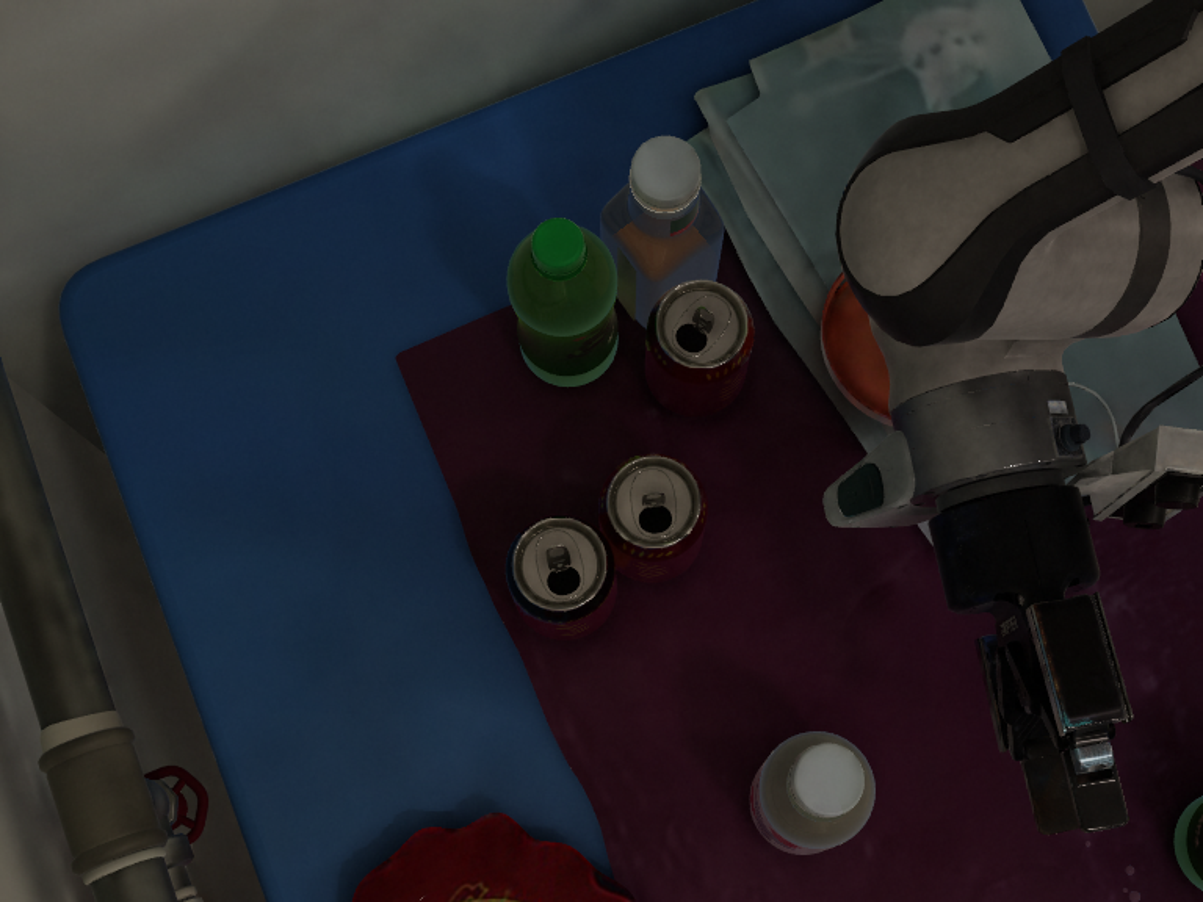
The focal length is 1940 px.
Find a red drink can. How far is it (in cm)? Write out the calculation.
Pixel: (649, 495)
Edges: (598, 518), (707, 518)
Span in the image = 707 - 598 = 109 px
Physical span ≈ 6.4 cm
Depth = focal length · physical span / span in the image = 1940 · 6.4 / 109 = 113.9 cm
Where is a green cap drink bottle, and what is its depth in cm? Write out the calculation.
Pixel: (578, 324)
Edges: (515, 314), (615, 301)
Span in the image = √((615 - 515)² + (314 - 301)²) = 101 px
Physical span ≈ 5.9 cm
Depth = focal length · physical span / span in the image = 1940 · 5.9 / 101 = 113.3 cm
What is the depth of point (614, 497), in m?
1.14
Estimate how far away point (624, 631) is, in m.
1.24
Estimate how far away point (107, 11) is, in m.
1.02
